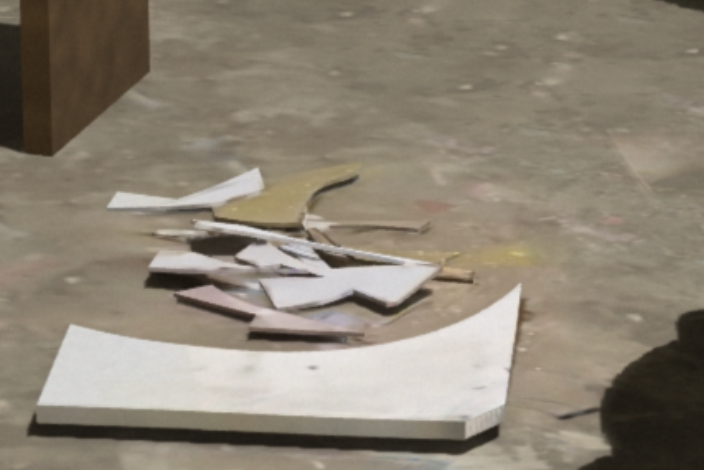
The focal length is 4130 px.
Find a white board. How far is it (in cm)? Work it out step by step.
Pixel: (122, 385)
Endpoints: (37, 403), (512, 360)
Size in pixels = sqrt((512 - 37)^2 + (403 - 360)^2) = 477 px
Real size ≈ 29.8 cm
Depth = focal length * real size / size in pixels = 4130 * 29.8 / 477 = 258.0 cm
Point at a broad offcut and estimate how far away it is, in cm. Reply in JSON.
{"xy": [325, 284], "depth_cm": 273.0}
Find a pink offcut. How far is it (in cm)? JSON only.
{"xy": [294, 322], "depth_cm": 267.1}
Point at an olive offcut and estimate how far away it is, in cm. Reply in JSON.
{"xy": [271, 208], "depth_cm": 286.4}
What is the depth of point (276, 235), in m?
2.805
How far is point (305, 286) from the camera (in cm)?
273.2
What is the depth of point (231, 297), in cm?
271.7
